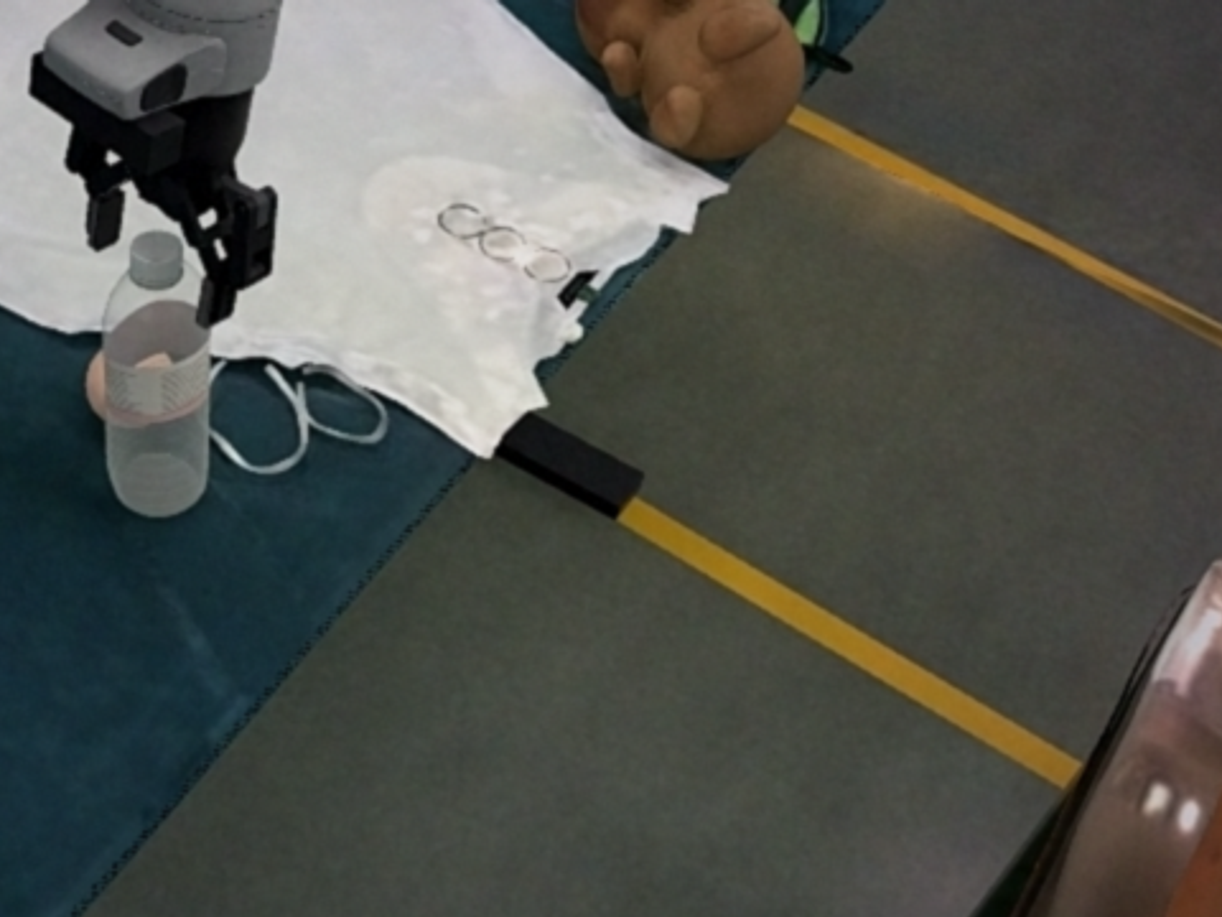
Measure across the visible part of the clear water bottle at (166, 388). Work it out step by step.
Real size: about 6.6 cm
Endpoints: (105, 388), (208, 388)
Size in the image = 208 - 105 = 103 px
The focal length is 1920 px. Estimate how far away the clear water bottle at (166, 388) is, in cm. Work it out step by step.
Distance = focal length * real size / size in the image = 1920 * 6.6 / 103 = 123.0 cm
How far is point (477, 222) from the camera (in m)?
1.526
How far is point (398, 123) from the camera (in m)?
1.592
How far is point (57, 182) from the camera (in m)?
1.500
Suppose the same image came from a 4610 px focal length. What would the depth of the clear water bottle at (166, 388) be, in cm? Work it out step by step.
Distance = focal length * real size / size in the image = 4610 * 6.6 / 103 = 295.4 cm
